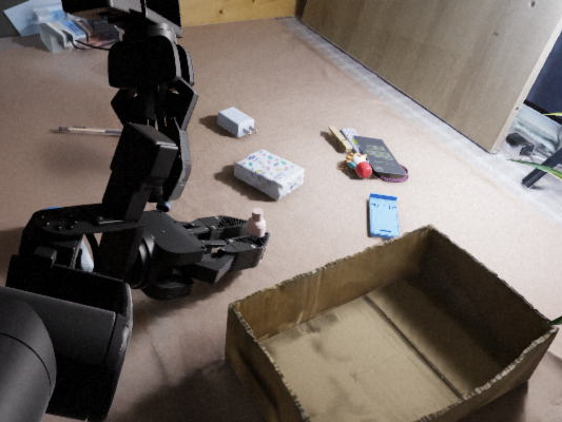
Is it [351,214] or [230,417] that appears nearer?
[230,417]

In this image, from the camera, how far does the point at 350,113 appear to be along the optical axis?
3.244 ft

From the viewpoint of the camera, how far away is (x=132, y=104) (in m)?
0.625

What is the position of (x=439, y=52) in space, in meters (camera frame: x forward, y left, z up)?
(0.999, -0.265, 0.266)

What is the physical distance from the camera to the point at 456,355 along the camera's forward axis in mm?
594

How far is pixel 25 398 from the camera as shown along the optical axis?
0.306 m

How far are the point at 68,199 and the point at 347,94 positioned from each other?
53.3cm

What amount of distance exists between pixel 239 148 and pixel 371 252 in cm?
32.6

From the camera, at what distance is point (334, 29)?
121.4cm

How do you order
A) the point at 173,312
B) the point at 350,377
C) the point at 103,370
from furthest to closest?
the point at 173,312
the point at 350,377
the point at 103,370

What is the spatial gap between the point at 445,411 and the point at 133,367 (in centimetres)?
27.7

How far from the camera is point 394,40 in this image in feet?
3.541

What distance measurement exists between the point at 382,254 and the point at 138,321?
10.25 inches

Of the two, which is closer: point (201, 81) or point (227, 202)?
point (227, 202)

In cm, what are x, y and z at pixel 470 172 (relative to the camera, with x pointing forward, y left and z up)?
(88.0, -28.0, 5.7)

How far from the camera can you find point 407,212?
0.783 m

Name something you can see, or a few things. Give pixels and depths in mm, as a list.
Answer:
- brown cardboard box [342, 341]: 591 mm
- white wall charger [239, 128]: 877 mm
- small pink bottle [255, 221]: 633 mm
- blue phone stand [389, 218]: 758 mm
- white tissue pack [281, 183]: 757 mm

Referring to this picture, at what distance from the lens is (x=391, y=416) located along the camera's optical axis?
529 millimetres
